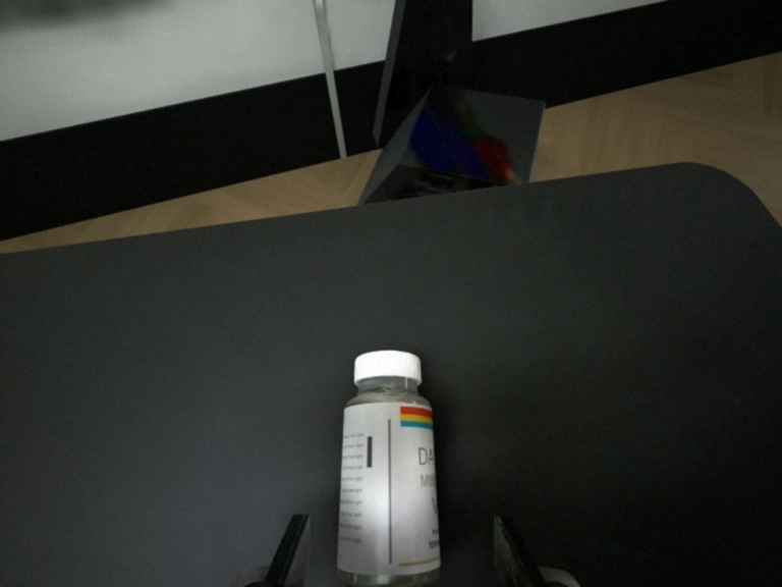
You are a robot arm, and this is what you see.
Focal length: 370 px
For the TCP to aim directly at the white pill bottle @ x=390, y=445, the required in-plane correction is 0.005 m left and 0.026 m up.
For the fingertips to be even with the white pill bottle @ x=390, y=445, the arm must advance 0.017 m.
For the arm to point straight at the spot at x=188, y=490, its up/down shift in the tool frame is 0.017 m down.
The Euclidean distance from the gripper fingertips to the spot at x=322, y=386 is 0.102 m.
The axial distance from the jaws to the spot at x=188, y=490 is 0.053 m.
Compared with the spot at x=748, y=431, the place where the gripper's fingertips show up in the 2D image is lower.
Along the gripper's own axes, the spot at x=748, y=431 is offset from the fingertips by 0.218 m right, 0.013 m up and 0.065 m forward.
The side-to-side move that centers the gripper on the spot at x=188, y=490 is 0.124 m left.
